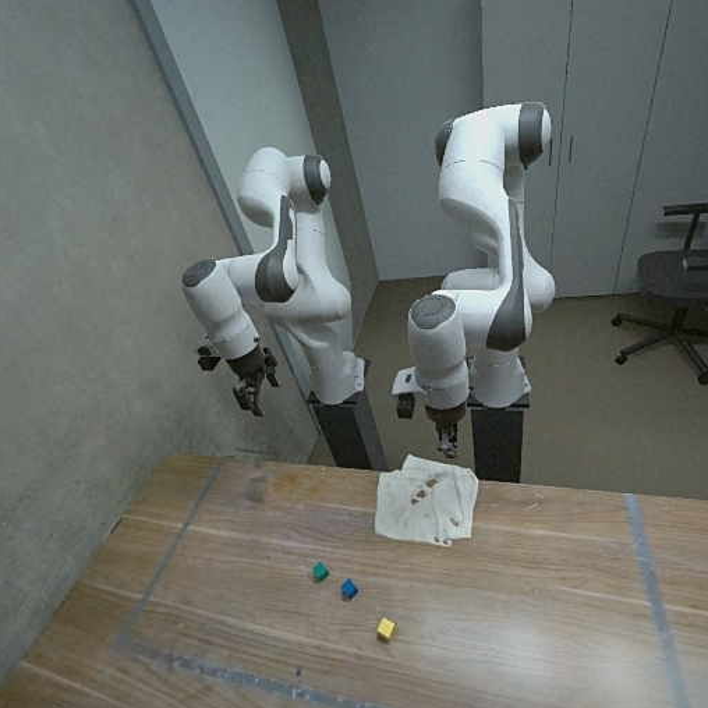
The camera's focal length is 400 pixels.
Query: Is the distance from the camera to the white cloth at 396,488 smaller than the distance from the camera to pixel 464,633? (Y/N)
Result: N.
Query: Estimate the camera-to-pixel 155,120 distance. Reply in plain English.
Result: I'd estimate 49.7 inches.
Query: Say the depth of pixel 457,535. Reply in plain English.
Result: It's about 33.9 inches away.
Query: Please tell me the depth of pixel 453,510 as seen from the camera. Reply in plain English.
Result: Approximately 35.7 inches.
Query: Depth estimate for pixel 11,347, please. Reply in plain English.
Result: That's 34.5 inches.
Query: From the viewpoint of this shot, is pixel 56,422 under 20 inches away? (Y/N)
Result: N.
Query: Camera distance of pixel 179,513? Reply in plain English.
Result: It's roughly 42.6 inches from the lens.
